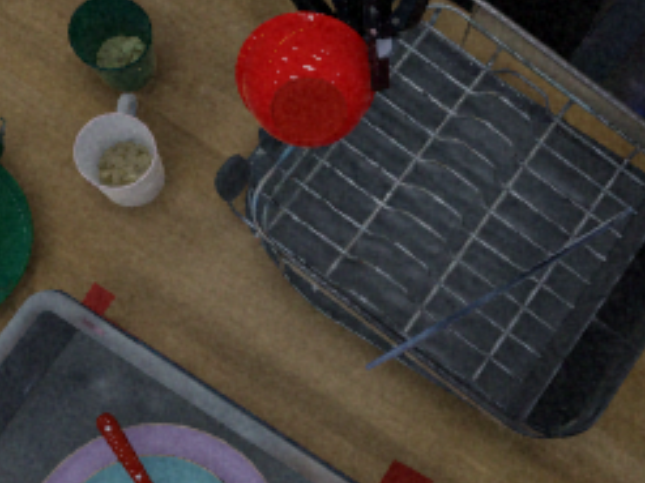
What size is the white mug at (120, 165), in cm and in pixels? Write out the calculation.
Real span ≈ 9.7 cm
Edges: (99, 115), (138, 205)
Apparent span = sqrt((138 - 99)^2 + (205 - 115)^2) = 98 px
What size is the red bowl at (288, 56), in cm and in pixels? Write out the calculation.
Real span ≈ 9.9 cm
Edges: (293, 13), (315, 148)
Apparent span = sqrt((315 - 293)^2 + (148 - 13)^2) = 137 px
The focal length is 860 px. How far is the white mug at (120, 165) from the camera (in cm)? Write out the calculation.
Distance from the camera = focal length * real span / apparent span = 860 * 9.7 / 98 = 85.1 cm
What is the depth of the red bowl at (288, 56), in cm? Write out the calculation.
Distance from the camera = focal length * real span / apparent span = 860 * 9.9 / 137 = 62.1 cm
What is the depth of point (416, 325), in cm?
84.5
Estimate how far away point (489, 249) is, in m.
0.845
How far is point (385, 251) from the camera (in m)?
0.855
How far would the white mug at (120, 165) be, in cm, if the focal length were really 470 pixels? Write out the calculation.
Distance from the camera = focal length * real span / apparent span = 470 * 9.7 / 98 = 46.5 cm
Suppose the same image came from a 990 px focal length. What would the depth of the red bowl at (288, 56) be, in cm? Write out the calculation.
Distance from the camera = focal length * real span / apparent span = 990 * 9.9 / 137 = 71.5 cm
